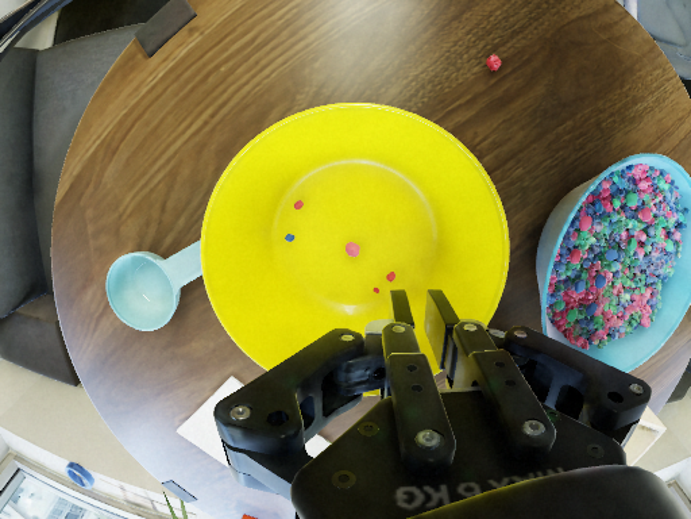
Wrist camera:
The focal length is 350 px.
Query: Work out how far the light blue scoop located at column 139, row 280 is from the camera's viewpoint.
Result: 25.9 centimeters
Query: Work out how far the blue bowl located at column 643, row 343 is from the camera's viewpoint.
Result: 22.0 centimeters
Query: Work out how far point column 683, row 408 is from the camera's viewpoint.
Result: 97.6 centimeters
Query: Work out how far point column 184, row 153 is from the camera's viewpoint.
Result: 23.1 centimeters
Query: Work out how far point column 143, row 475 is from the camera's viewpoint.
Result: 73.2 centimeters
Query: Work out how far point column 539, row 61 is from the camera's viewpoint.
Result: 20.3 centimeters
